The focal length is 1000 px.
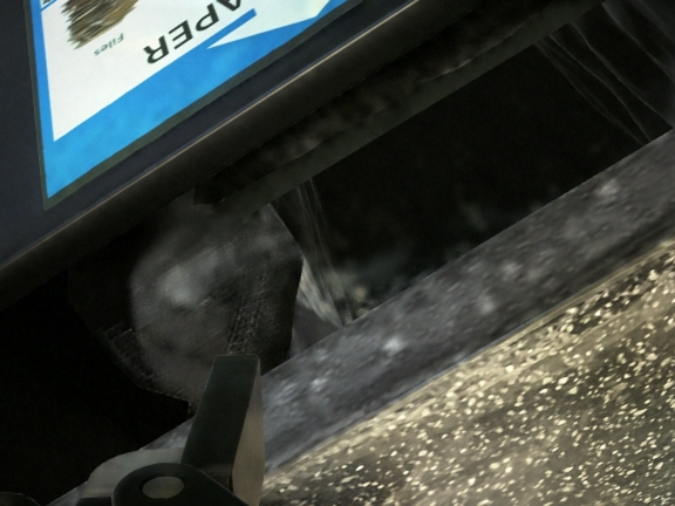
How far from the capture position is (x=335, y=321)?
74.4cm

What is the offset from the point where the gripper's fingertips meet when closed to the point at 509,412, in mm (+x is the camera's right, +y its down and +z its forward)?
(18, 23, 105)

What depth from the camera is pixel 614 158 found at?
0.821m

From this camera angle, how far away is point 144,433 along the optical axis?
542 millimetres

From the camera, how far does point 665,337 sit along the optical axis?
0.902 ft

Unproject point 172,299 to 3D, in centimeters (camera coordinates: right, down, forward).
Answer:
(-8.1, 2.3, 49.4)

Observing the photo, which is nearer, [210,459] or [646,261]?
[210,459]

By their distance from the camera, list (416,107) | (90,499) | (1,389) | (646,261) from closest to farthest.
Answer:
(90,499), (646,261), (1,389), (416,107)

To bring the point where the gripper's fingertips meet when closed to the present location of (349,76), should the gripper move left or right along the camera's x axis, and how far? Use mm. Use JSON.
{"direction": "left", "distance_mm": 26}

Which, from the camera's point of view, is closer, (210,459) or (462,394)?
(210,459)

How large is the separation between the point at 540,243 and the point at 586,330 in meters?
0.027

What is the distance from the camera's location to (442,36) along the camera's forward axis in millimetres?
449

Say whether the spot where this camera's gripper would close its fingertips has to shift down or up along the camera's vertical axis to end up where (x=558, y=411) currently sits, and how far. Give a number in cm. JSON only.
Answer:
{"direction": "down", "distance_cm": 2.4}

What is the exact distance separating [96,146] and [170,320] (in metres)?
0.103

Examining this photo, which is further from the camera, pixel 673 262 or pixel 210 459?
pixel 673 262

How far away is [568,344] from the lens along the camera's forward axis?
0.871 feet

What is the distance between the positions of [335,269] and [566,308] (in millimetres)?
594

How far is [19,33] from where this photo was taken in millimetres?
555

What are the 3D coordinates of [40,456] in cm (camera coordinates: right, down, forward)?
(-13.0, 8.9, 43.6)

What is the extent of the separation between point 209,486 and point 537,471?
206mm

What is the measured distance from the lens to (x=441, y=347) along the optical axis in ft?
0.871

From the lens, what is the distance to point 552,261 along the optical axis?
0.264 metres

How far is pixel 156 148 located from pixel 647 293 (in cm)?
22.8

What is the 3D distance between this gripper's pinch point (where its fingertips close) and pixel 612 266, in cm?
9.2

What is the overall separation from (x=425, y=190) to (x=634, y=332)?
2.079 feet

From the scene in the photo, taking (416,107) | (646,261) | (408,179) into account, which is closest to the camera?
(646,261)

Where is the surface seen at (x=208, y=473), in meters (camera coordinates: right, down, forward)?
(-0.016, 0.027, 0.123)
